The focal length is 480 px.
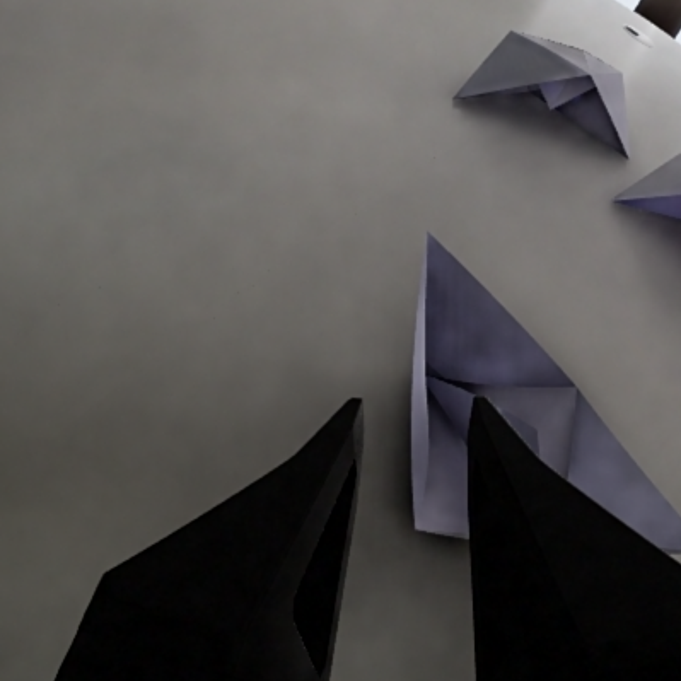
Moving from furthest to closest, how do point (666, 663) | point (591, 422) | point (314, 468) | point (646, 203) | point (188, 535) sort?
point (646, 203)
point (591, 422)
point (314, 468)
point (188, 535)
point (666, 663)

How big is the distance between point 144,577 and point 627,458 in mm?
177

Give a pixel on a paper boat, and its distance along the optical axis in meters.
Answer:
[589, 81], 0.301 meters

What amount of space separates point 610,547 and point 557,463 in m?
0.162

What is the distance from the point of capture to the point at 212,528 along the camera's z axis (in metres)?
0.060

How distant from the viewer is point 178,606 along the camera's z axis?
0.147 ft

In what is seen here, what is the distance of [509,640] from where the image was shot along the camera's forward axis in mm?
78

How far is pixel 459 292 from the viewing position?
0.582 feet

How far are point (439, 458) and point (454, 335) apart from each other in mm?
51

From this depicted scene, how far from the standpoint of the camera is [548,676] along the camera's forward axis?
0.042m

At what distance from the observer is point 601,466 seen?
175 mm

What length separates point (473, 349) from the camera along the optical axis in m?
0.196

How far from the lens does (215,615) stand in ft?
0.145

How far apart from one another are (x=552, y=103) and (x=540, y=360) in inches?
9.57

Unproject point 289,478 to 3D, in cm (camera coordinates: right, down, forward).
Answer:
(-0.8, 2.2, 7.4)

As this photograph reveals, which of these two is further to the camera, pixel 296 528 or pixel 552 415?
pixel 552 415

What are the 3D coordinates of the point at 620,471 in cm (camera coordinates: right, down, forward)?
(10.8, 5.6, 16.4)

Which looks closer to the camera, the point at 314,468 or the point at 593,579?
the point at 593,579
